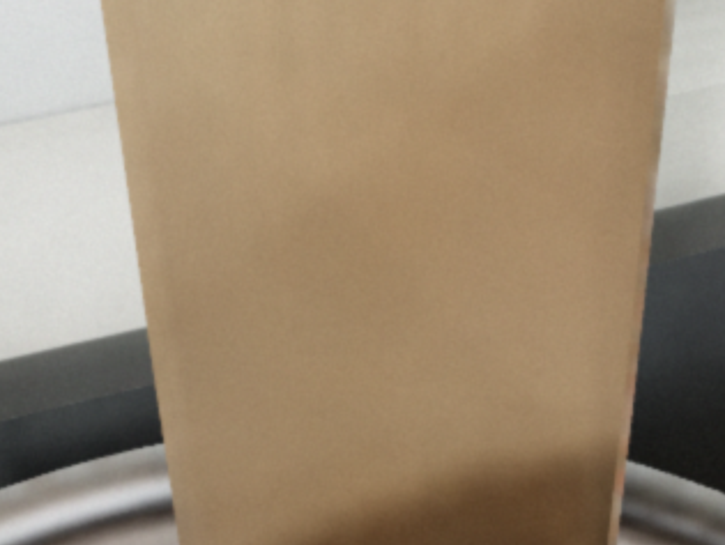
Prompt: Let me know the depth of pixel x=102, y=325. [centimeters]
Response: The depth of pixel x=102, y=325 is 15.0 centimetres.

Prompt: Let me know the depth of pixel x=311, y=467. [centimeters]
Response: The depth of pixel x=311, y=467 is 4.2 centimetres.

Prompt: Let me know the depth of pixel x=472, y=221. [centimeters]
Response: The depth of pixel x=472, y=221 is 3.5 centimetres.

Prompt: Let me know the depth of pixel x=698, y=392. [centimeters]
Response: The depth of pixel x=698, y=392 is 14.0 centimetres.

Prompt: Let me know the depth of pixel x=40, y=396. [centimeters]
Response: The depth of pixel x=40, y=396 is 14.2 centimetres.

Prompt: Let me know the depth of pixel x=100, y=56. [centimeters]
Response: The depth of pixel x=100, y=56 is 15.7 centimetres.

